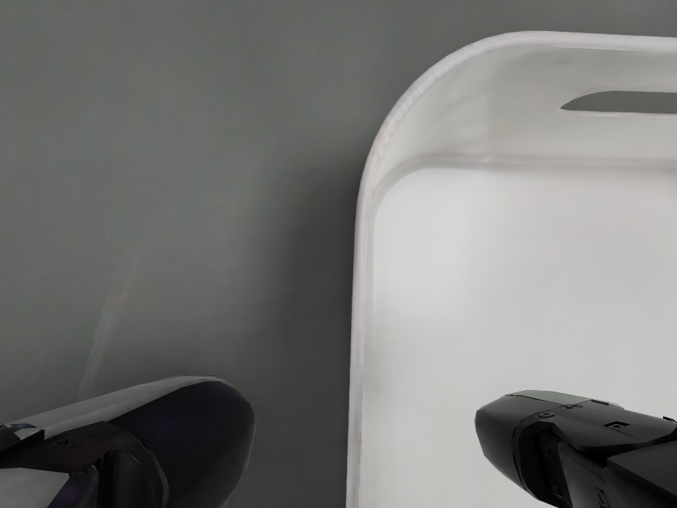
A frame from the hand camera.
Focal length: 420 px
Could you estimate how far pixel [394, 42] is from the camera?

roughly 18.5 cm

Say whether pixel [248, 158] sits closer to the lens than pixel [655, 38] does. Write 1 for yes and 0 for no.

0

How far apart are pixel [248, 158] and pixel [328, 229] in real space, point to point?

roughly 4.6 cm

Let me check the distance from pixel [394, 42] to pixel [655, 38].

roughly 10.9 cm

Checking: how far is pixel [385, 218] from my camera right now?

roughly 18.5 cm

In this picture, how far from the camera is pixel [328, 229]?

roughly 18.5 cm

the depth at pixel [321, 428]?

roughly 18.7 cm

